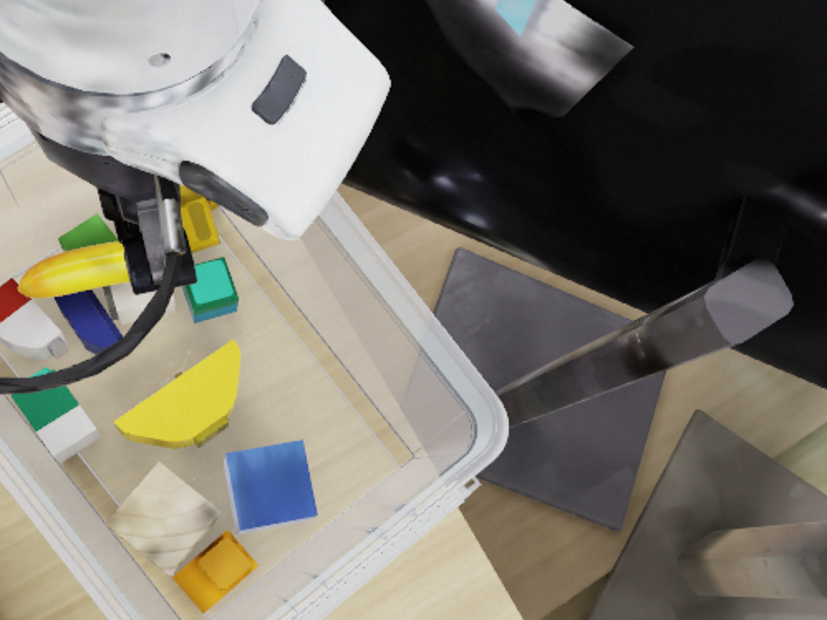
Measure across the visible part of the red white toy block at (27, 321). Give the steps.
True size ≈ 3.4 cm
Edges: (3, 344), (41, 310)
Apparent size = √((41 - 3)² + (344 - 310)²) = 51 px
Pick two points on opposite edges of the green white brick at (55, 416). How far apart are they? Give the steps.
True size ≈ 3.2 cm
Edges: (35, 430), (77, 401)
Apparent size = √((77 - 35)² + (430 - 401)²) = 51 px
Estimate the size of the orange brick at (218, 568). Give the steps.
True size ≈ 4.9 cm
Edges: (187, 596), (243, 547)
Apparent size = √((243 - 187)² + (596 - 547)²) = 74 px
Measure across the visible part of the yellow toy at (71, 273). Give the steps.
True size ≈ 2.6 cm
Edges: (67, 252), (76, 293)
Apparent size = √((76 - 67)² + (293 - 252)²) = 42 px
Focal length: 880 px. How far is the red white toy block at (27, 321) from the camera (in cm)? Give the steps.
Distance = focal length × true size / apparent size = 880 × 3.4 / 51 = 58.7 cm
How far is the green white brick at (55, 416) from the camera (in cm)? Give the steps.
Distance = focal length × true size / apparent size = 880 × 3.2 / 51 = 55.2 cm
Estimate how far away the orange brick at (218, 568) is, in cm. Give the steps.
Distance = focal length × true size / apparent size = 880 × 4.9 / 74 = 58.3 cm
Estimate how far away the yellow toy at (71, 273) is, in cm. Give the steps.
Distance = focal length × true size / apparent size = 880 × 2.6 / 42 = 54.5 cm
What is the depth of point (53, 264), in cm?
55.8
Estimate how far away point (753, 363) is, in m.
0.900
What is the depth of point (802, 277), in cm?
53.9
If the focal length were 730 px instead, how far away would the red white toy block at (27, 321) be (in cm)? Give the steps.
Distance = focal length × true size / apparent size = 730 × 3.4 / 51 = 48.7 cm
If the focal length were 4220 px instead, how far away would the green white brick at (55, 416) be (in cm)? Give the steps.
Distance = focal length × true size / apparent size = 4220 × 3.2 / 51 = 264.8 cm
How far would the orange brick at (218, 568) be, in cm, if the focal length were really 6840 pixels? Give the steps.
Distance = focal length × true size / apparent size = 6840 × 4.9 / 74 = 452.9 cm
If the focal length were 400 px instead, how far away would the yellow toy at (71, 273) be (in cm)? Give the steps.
Distance = focal length × true size / apparent size = 400 × 2.6 / 42 = 24.8 cm
